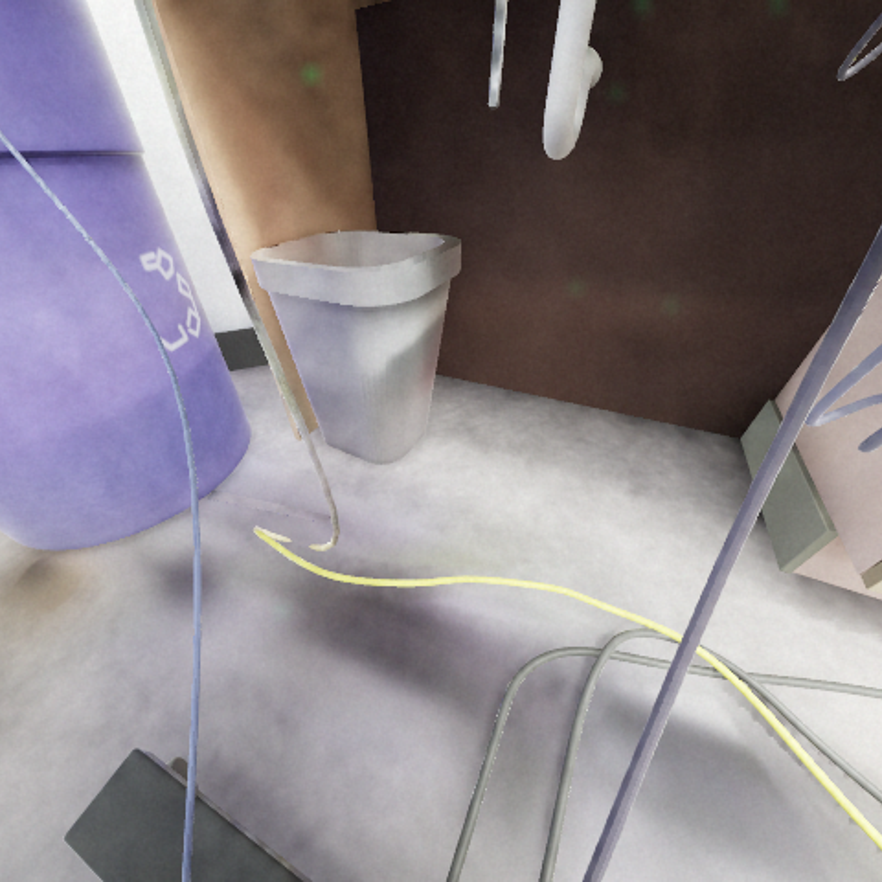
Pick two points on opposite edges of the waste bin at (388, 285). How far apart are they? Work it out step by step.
Real span ~ 44.5 cm
Edges: (355, 230), (355, 457)
Apparent span = 457 - 230 = 227 px
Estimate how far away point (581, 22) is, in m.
0.381
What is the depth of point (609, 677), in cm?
41.7
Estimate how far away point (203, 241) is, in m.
0.862
